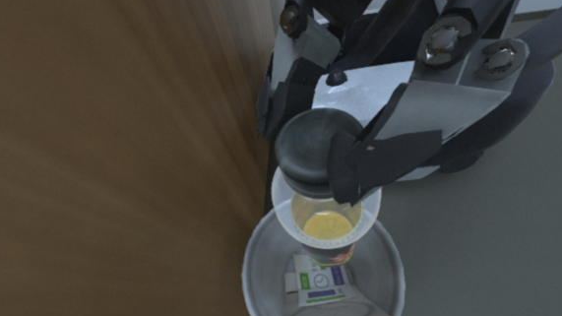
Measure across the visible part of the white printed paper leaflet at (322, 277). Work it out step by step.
Physical size ≈ 13.9 cm
Edges: (297, 280), (347, 275)
Size in the image = √((347 − 297)² + (280 − 275)²) = 50 px
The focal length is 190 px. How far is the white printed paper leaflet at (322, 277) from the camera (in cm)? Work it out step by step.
Distance = focal length × physical size / size in the image = 190 × 13.9 / 50 = 52.8 cm
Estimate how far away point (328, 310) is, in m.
0.372
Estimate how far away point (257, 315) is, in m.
0.308
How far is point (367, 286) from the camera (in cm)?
43.5
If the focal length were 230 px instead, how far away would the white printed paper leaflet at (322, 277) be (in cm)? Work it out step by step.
Distance = focal length × physical size / size in the image = 230 × 13.9 / 50 = 63.9 cm
